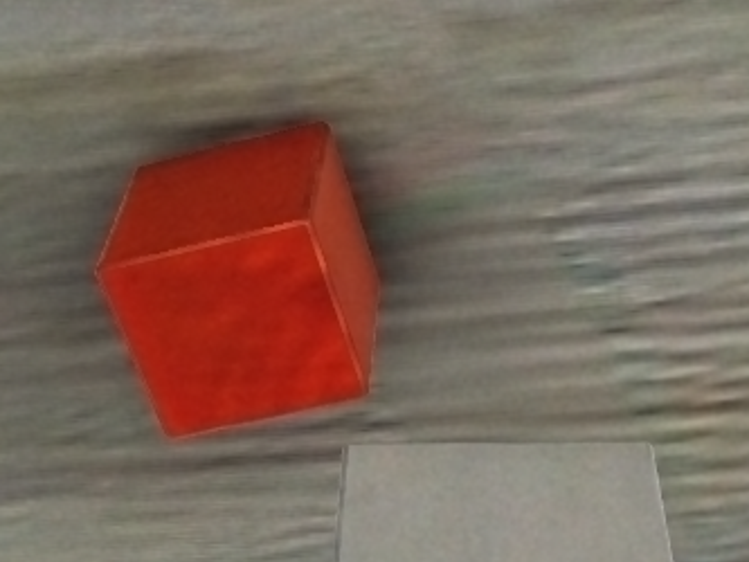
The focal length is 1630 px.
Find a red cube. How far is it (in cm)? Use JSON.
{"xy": [230, 275], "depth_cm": 21.0}
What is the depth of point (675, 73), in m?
0.23
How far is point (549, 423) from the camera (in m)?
0.26
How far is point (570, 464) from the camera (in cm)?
14.9
